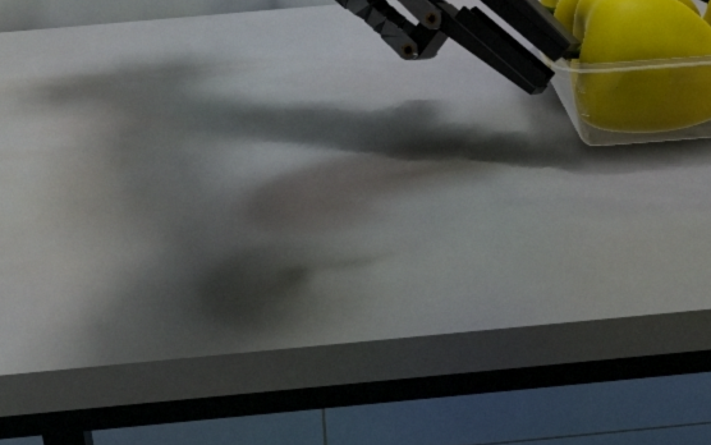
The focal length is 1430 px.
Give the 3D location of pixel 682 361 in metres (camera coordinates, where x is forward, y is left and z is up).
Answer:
(0.619, -0.141, -0.060)

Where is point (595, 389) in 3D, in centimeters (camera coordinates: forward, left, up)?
(193.0, -32.2, -22.4)

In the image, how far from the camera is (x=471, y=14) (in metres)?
0.70

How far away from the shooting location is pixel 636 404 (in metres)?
1.89

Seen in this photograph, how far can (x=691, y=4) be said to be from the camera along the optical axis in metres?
0.77

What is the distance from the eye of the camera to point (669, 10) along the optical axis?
27.13 inches

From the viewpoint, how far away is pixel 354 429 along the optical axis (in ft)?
6.18

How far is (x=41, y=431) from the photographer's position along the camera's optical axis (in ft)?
2.02

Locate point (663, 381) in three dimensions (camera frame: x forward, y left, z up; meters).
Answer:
(1.935, -0.415, -0.214)

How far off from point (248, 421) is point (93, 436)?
205 mm

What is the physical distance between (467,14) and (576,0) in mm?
80

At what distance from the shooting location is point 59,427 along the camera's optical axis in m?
0.61

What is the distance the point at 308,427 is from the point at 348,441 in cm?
6.6

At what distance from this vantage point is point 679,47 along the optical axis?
68.8cm

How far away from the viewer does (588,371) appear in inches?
24.33
